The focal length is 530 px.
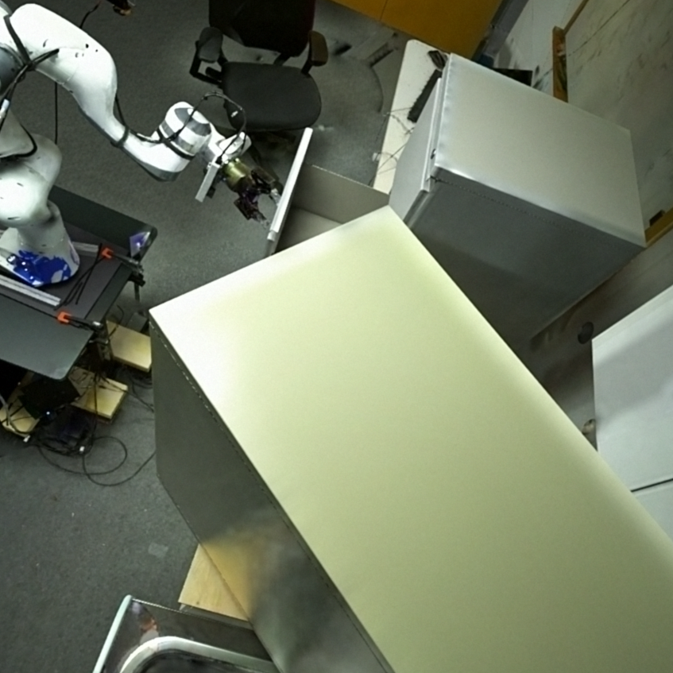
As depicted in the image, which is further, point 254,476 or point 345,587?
point 254,476

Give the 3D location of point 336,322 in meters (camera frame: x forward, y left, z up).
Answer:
(0.661, 0.000, 0.018)

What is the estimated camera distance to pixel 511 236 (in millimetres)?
1112

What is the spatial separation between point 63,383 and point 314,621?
1.672 m

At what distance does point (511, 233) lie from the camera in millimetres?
1105

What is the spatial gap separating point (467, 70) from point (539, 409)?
846mm

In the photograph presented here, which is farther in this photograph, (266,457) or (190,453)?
(190,453)

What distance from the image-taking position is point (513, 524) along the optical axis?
0.600 meters

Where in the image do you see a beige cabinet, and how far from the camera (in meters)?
[353,555], 0.534 meters

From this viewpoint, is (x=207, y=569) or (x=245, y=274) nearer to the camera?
(x=245, y=274)

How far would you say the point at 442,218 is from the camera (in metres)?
1.110

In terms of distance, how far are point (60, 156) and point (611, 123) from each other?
1.339 metres

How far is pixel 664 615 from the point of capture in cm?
59.8

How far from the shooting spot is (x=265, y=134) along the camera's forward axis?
9.815 feet

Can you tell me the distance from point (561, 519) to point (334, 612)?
11.31 inches

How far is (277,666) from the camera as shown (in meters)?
1.114

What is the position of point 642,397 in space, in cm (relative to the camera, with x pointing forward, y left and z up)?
(99.0, -58.3, -11.7)

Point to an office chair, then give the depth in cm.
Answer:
(249, 9), 255.3 cm

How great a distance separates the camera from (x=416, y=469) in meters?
0.598
